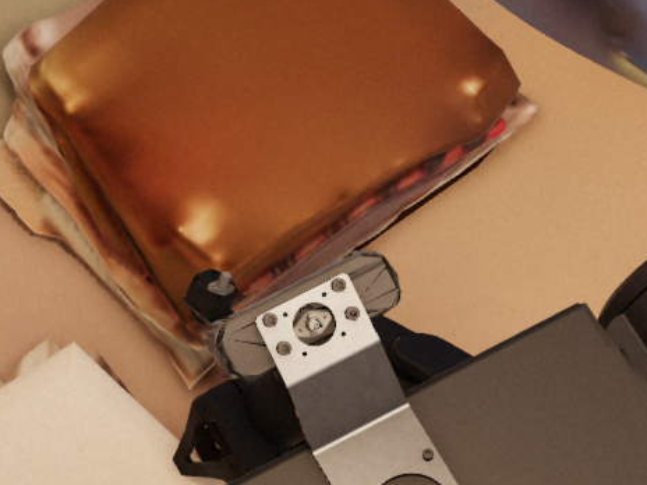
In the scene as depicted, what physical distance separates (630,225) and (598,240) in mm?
28

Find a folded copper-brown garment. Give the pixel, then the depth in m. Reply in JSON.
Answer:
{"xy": [340, 35], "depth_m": 2.231}

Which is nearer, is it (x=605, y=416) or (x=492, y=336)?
(x=605, y=416)

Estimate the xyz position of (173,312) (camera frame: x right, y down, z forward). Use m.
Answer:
(-0.111, 0.052, 2.228)

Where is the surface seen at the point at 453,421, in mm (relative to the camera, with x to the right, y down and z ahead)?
(63, 86, 1446)

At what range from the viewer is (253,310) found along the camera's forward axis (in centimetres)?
142.4

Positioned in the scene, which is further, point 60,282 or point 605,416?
point 60,282

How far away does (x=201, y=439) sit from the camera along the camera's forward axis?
83.98 inches

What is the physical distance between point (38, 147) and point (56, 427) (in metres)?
0.257

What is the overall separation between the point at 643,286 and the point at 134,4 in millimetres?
848

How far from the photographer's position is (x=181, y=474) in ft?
6.952

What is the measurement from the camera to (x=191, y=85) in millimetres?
2226

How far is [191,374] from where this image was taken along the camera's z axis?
2225 millimetres

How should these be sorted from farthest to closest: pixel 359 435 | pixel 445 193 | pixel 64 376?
pixel 445 193, pixel 64 376, pixel 359 435

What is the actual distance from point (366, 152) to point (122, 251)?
0.199 meters

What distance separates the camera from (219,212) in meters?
2.196

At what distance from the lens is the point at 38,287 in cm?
227.7

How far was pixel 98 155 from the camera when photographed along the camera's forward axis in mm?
2219
